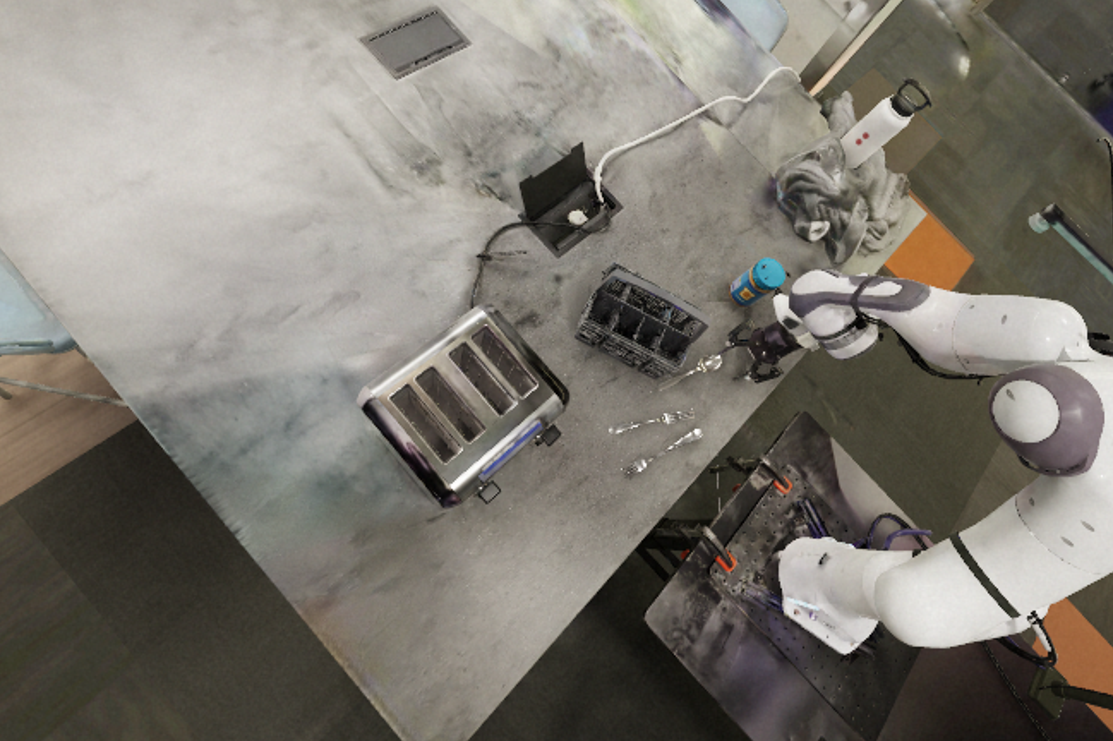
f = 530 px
Prompt: Planning a pinch grasp: is the dark grey cutlery basket @ (x=669, y=342) narrower than the 0.3 m finger gap?
Response: Yep

Prompt: Now find how far the white water bottle @ (x=875, y=134) is from the black outlet box @ (x=544, y=194).
Response: 0.91 m

